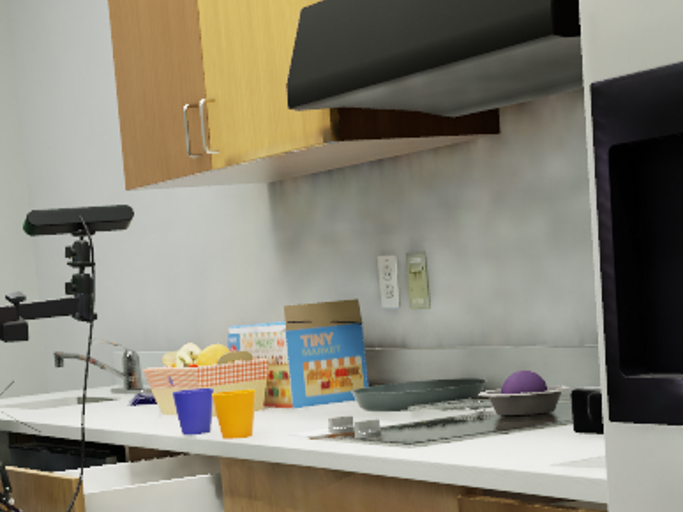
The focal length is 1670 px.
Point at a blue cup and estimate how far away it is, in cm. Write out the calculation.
Position in the image: (200, 403)
Endpoints: (192, 388), (192, 434)
Size in the image = 434 - 388 = 46 px
Physical size ~ 8.3 cm
Depth = focal length * physical size / size in the image = 1670 * 8.3 / 46 = 301.3 cm
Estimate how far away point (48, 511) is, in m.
2.895
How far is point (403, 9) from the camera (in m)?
2.576
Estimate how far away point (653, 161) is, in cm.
160.5
